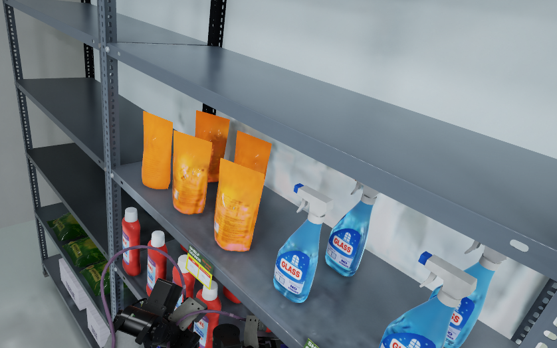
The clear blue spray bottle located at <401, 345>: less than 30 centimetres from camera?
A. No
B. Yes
A
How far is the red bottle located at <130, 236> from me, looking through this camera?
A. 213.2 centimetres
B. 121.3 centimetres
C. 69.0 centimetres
B
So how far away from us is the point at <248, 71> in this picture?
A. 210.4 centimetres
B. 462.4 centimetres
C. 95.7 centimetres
C
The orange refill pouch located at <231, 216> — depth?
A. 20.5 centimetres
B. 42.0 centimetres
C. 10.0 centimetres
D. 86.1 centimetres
D
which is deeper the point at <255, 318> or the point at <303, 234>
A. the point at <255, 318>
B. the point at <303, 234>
A
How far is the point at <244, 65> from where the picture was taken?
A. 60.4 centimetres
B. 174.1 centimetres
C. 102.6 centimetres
C
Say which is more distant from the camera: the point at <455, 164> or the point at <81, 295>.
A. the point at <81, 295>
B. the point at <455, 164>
A
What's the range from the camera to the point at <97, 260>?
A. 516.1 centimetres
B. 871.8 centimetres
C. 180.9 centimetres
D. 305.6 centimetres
C
